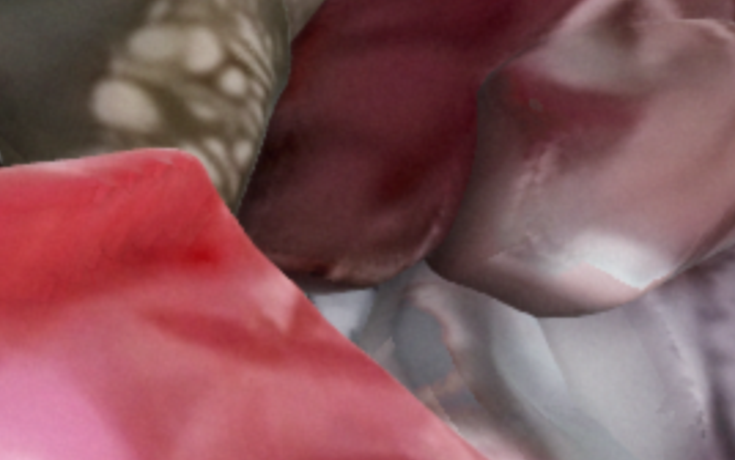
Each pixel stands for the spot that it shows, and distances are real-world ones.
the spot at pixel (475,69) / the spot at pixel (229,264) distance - 10 centimetres.
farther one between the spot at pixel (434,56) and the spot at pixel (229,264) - The spot at pixel (434,56).
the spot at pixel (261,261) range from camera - 27 centimetres.
